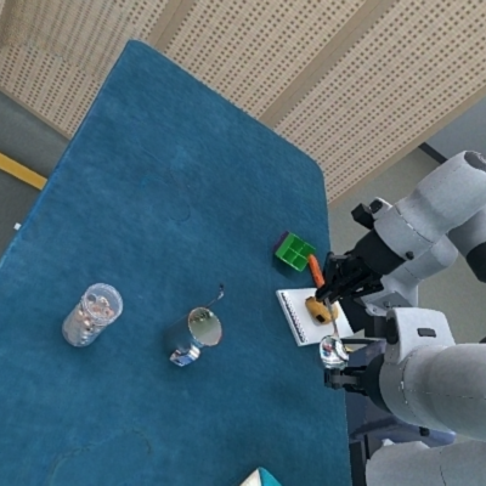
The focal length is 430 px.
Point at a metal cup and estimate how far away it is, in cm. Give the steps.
Position in the image: (181, 350)
Edges: (189, 313), (214, 343)
Span in the image = sqrt((214 - 189)^2 + (343 - 313)^2) = 39 px
Real span: about 6.5 cm
Distance from the camera = focal length * real span / span in the image = 430 * 6.5 / 39 = 71.7 cm
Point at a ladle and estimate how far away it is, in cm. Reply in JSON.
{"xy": [327, 351], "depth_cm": 76.0}
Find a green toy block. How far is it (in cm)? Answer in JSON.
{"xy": [300, 254], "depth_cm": 100.1}
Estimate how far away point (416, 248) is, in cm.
67.5
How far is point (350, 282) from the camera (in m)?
0.781
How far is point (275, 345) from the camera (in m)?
0.859
